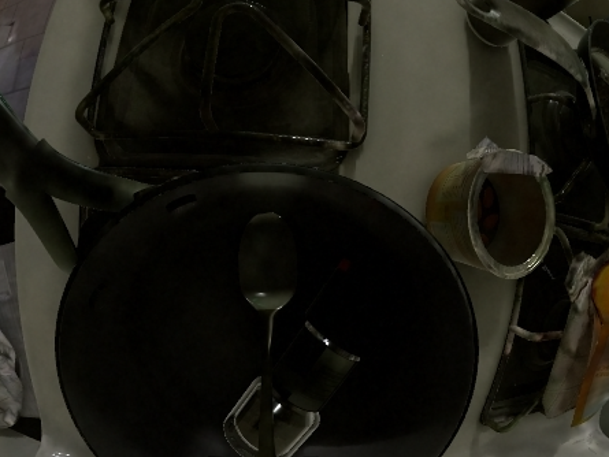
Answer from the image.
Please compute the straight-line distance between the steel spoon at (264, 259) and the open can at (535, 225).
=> ~0.204 metres
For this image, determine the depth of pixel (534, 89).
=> ~0.269 metres
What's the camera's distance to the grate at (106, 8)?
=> ~0.177 metres
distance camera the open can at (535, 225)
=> ~0.201 metres
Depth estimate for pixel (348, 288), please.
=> ~0.143 metres
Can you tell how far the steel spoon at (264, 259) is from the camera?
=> ~0.170 metres
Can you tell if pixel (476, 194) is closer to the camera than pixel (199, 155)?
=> yes
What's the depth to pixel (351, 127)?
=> ~0.232 metres
